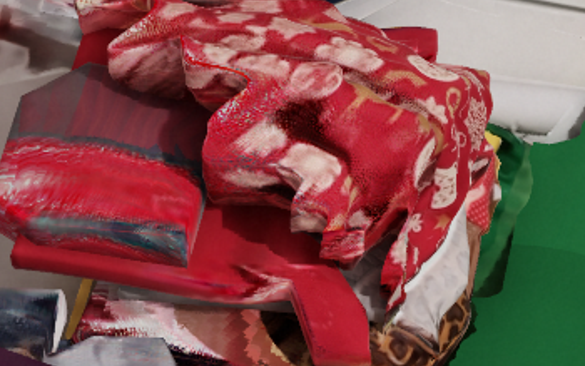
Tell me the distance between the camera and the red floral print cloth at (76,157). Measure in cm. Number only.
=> 137
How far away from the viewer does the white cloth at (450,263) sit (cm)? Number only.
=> 142
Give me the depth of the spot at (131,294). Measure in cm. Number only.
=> 139
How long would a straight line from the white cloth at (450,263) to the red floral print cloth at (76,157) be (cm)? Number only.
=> 23
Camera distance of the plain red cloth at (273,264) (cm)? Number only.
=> 137
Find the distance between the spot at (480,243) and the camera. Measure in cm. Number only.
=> 148
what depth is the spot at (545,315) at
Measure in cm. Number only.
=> 145
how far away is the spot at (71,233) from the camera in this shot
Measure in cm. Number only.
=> 135
